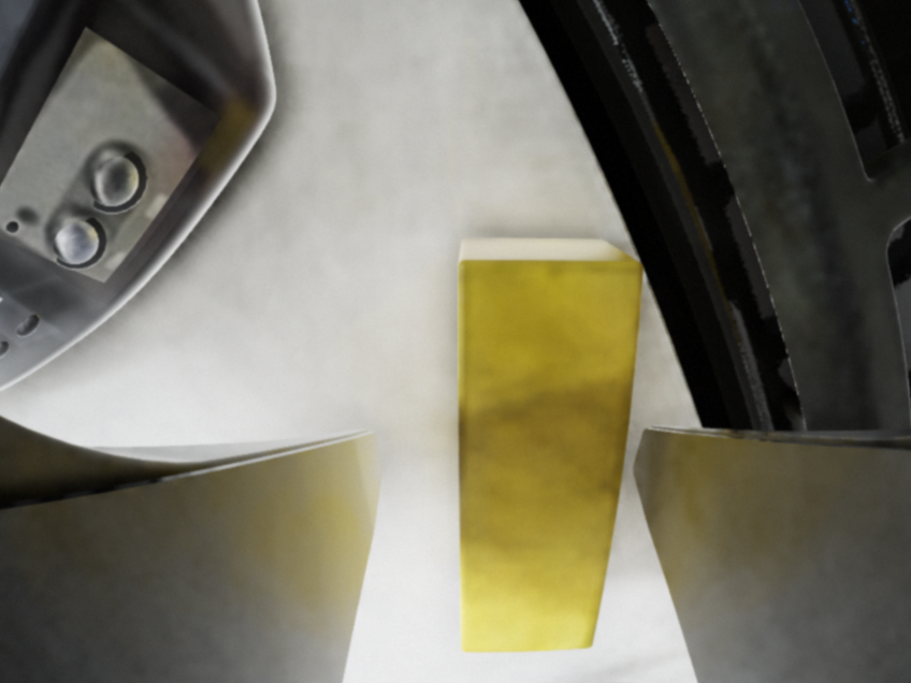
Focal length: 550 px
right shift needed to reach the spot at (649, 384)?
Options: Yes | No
Yes
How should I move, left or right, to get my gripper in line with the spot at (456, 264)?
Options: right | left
left
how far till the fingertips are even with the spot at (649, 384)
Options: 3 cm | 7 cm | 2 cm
2 cm
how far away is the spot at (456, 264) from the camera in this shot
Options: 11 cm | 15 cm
11 cm
